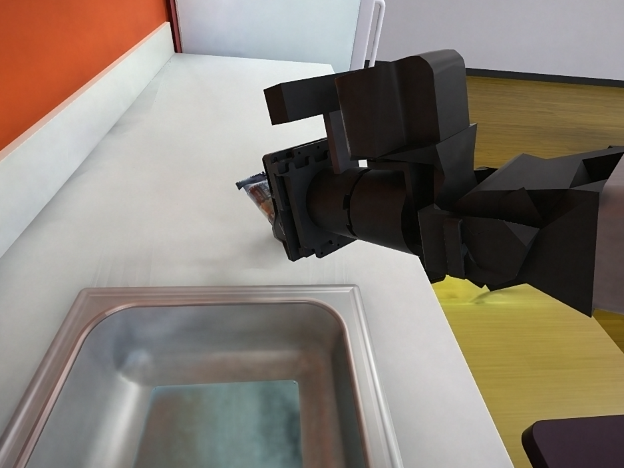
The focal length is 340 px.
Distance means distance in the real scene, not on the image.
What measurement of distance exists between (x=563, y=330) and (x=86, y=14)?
79.03 inches

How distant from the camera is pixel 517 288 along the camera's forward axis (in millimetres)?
1688

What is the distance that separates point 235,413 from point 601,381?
1.581 metres

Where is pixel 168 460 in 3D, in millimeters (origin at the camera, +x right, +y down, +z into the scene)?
(-170, 269, 408)

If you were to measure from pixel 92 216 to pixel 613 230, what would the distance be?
628 millimetres

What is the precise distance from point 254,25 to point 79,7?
2.309 feet

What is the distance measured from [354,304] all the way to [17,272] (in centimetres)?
45.0

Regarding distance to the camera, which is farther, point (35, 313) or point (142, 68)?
point (142, 68)

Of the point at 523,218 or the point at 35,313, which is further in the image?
the point at 35,313

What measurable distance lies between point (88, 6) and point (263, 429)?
2.861 feet

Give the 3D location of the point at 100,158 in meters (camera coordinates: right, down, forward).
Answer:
(-0.424, -0.153, 0.676)

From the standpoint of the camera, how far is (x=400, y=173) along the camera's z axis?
0.214m

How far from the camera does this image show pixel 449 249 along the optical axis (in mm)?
166

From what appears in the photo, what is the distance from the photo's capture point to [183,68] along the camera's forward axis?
1142mm

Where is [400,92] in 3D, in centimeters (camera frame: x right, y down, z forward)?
(4.7, -7.6, 17.8)

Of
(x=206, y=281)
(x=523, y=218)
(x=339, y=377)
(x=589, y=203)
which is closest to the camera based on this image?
(x=589, y=203)

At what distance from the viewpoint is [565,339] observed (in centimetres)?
148.3

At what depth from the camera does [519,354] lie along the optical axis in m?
1.408

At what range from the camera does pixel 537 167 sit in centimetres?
17.4

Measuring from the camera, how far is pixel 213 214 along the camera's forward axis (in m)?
0.574

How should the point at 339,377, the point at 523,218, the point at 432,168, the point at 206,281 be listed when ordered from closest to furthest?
the point at 523,218 → the point at 432,168 → the point at 339,377 → the point at 206,281

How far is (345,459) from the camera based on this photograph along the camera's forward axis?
38.8cm
